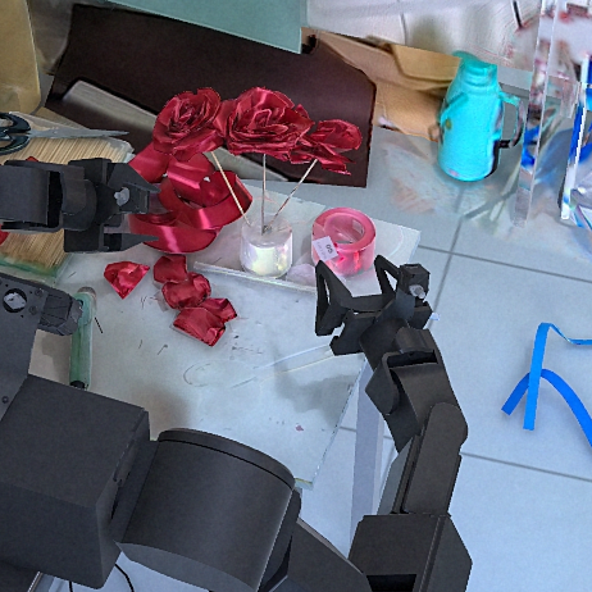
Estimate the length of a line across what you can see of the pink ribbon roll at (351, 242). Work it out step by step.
Real size: about 7.5 cm
Endpoints: (311, 242), (375, 242)
Size in pixels = 375 - 311 = 64 px
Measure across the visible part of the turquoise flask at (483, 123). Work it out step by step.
Real size: about 13.7 cm
Endpoints: (442, 115), (522, 131)
Size in pixels = sqrt((522 - 442)^2 + (131 - 115)^2) = 82 px
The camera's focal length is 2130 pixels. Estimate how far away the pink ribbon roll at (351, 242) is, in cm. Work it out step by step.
Distance = focal length * real size / size in pixels = 2130 * 7.5 / 64 = 249.6 cm
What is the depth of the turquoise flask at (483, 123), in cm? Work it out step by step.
Distance = focal length * real size / size in pixels = 2130 * 13.7 / 82 = 355.9 cm
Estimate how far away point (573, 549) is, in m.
3.160
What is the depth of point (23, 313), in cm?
175.4
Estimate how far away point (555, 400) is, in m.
3.338
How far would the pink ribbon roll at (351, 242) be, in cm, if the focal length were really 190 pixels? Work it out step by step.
Distance = focal length * real size / size in pixels = 190 * 7.5 / 64 = 22.3 cm
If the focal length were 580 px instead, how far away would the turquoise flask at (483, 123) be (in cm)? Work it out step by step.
Distance = focal length * real size / size in pixels = 580 * 13.7 / 82 = 96.9 cm
